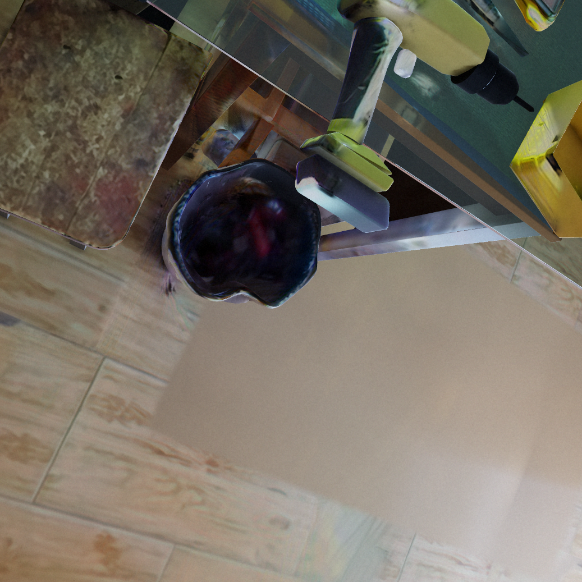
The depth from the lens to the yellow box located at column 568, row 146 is six hundred thirty-five millimetres.
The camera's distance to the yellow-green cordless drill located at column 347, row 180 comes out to five hundred three millimetres.
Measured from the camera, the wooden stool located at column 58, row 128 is seven hundred one millimetres away.
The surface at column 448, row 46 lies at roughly five hundred fourteen millimetres from the camera.
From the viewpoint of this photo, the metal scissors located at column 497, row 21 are five hundred eighty-eight millimetres away.
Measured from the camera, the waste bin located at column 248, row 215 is one thousand one hundred thirteen millimetres away.
